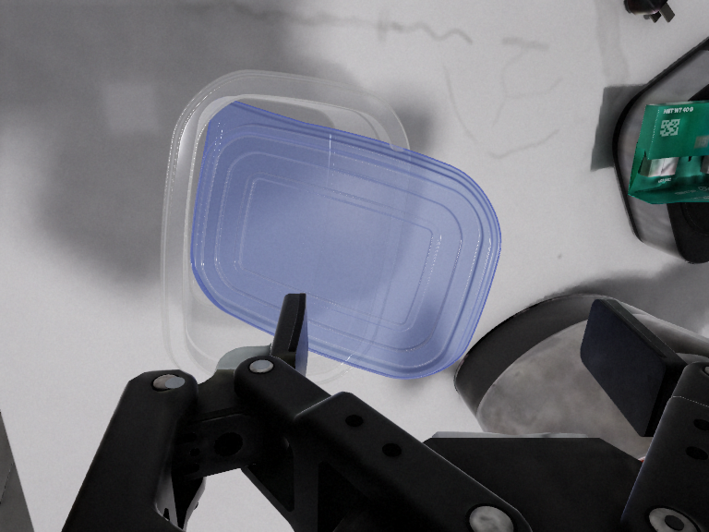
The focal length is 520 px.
1. Could you work out the distance between the blue lid near (413, 246) and the point at (442, 54), in cm? Use a full sentence.
The direct distance between the blue lid near (413, 246) and the point at (442, 54) works out to 13.0 cm.
2. Which is at a greater distance from the camera, the point at (519, 502) or the blue lid near (413, 246)? Use a full sentence.
From the camera's viewpoint, the farther of the point at (519, 502) and the blue lid near (413, 246) is the blue lid near (413, 246).
3. Estimate the camera's range to the point at (472, 158). In cm, please. Use a full sentence.
From the viewpoint of this photo, the point at (472, 158) is 34.3 cm away.
4. distance from camera to the point at (442, 54), in cm? Use a full sentence.
The z-distance from the camera to the point at (442, 54) is 30.8 cm.
5. What's the range from the camera to the point at (618, 41), in cm? Use a full sentence.
The point at (618, 41) lies at roughly 34.9 cm from the camera.
6. Give me the range from the camera to the point at (618, 65). In cm, please. Use a full sentence.
The point at (618, 65) sits 35.7 cm from the camera.
7. Hey, which is nearer the camera, the point at (476, 147) or the point at (463, 496)? Use a full sentence.
Of the point at (463, 496) and the point at (476, 147), the one nearer the lens is the point at (463, 496).
8. Find the real distance, not the image one, between the point at (519, 502) and the point at (476, 147). In cm, please. Use a full sentence.
The point at (519, 502) and the point at (476, 147) are 28.9 cm apart.
